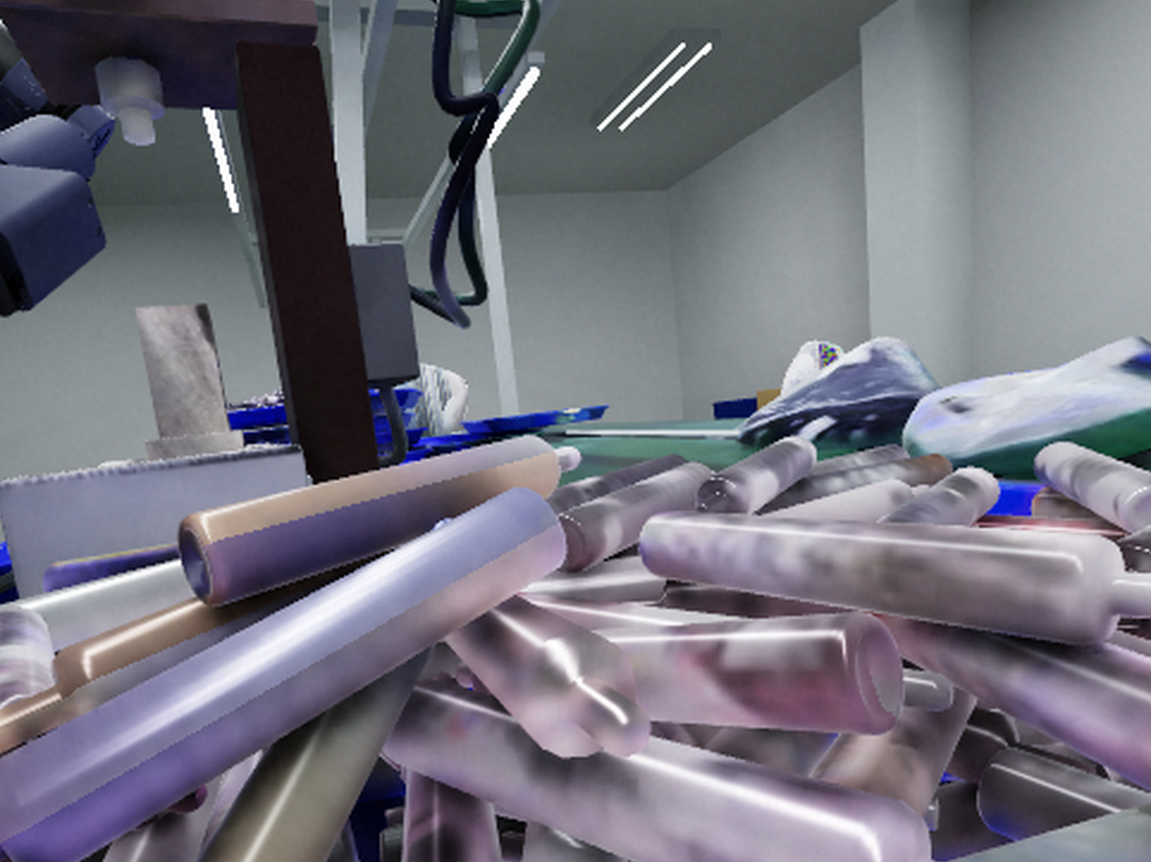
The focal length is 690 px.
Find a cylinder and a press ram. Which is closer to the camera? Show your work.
Cylinder: at (739, 483), depth ≈ 13.4 cm
Press ram: at (130, 87), depth ≈ 28.1 cm
Compare the depths: 13.4 < 28.1
Closer to the camera: cylinder
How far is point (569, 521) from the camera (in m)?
0.118
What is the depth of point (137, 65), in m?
0.282
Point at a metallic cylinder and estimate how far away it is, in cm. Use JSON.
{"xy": [397, 495], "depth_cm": 9.0}
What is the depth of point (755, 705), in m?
0.065
